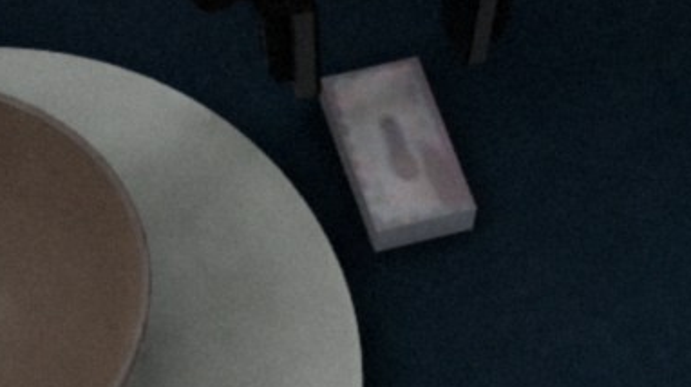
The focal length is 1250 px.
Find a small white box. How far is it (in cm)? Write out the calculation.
Position in the image: (413, 185)
Edges: (345, 172), (448, 134)
Apparent size = sqrt((448 - 345)^2 + (172 - 134)^2) = 110 px
Actual size: about 3.2 cm
Depth = focal length * actual size / apparent size = 1250 * 3.2 / 110 = 36.4 cm
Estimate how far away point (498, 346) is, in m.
0.350
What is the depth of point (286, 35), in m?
0.330
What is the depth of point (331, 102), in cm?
37.1
